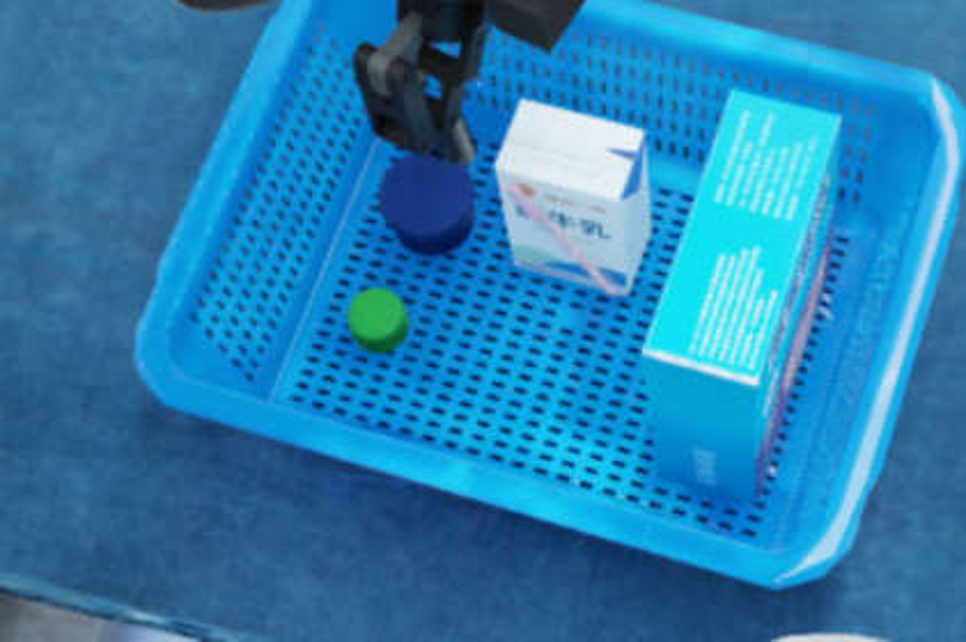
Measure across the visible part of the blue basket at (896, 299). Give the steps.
Actual span ≈ 35.2 cm
Edges: (213, 139), (915, 350)
Span in pixels = √((915 − 213)² + (350 − 139)²) = 733 px
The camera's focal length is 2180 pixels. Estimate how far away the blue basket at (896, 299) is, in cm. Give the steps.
Depth = focal length × actual span / span in pixels = 2180 × 35.2 / 733 = 104.7 cm
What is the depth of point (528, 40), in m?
0.836
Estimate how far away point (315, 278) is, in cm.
113.7
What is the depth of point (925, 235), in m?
1.013
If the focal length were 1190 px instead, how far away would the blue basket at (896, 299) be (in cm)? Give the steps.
Depth = focal length × actual span / span in pixels = 1190 × 35.2 / 733 = 57.1 cm
